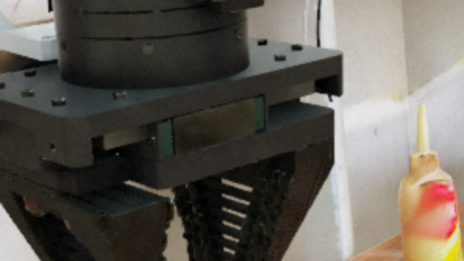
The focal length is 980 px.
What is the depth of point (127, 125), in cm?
25.2
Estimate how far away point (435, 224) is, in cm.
62.2
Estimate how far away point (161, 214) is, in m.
0.265
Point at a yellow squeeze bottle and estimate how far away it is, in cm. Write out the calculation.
Position in the image: (438, 257)
Opposite edges: (398, 198), (456, 194)
Size in pixels = √((456 - 398)² + (198 - 194)²) = 58 px
Physical size ≈ 3.6 cm
Distance = focal length × physical size / size in pixels = 980 × 3.6 / 58 = 60.8 cm
